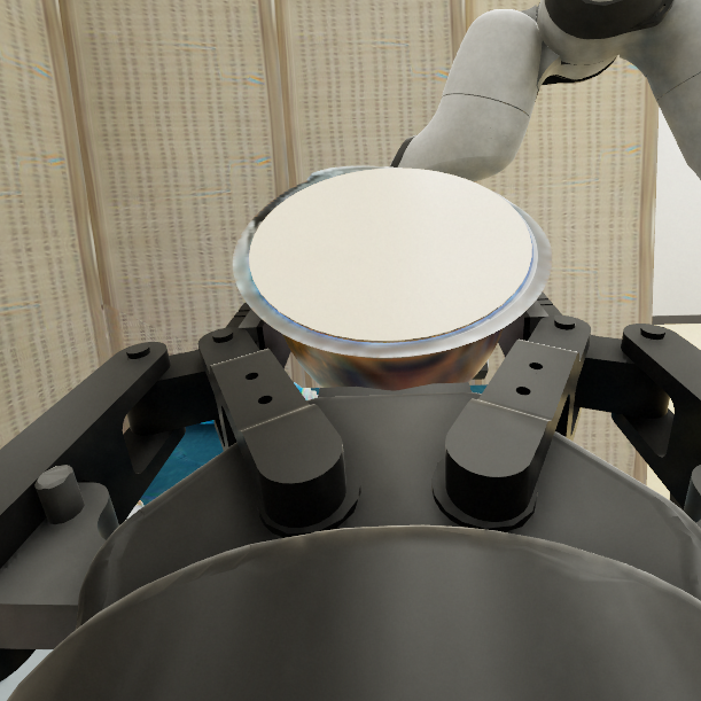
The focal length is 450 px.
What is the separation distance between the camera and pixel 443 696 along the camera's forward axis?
0.080ft

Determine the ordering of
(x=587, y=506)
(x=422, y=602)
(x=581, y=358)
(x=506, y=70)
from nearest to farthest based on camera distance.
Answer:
(x=422, y=602)
(x=587, y=506)
(x=581, y=358)
(x=506, y=70)

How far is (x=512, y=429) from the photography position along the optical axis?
0.066 metres

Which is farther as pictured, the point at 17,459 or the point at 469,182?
the point at 469,182

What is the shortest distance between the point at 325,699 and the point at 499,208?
130 mm

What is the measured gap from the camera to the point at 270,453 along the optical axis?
67 mm

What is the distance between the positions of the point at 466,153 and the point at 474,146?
0.011 metres

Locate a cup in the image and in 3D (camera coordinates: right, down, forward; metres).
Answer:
(366, 236), at (0.005, -0.035, 0.127)

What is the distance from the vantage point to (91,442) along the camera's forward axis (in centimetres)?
9.0

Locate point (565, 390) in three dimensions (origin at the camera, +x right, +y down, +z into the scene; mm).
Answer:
(38, 6, 79)

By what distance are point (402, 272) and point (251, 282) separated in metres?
0.040

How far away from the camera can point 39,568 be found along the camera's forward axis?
75 mm

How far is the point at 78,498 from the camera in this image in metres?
0.082

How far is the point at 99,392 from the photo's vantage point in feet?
0.326

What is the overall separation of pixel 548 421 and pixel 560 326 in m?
0.046

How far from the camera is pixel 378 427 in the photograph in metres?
0.083

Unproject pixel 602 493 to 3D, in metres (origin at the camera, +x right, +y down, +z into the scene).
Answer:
(0.036, 0.019, 0.066)
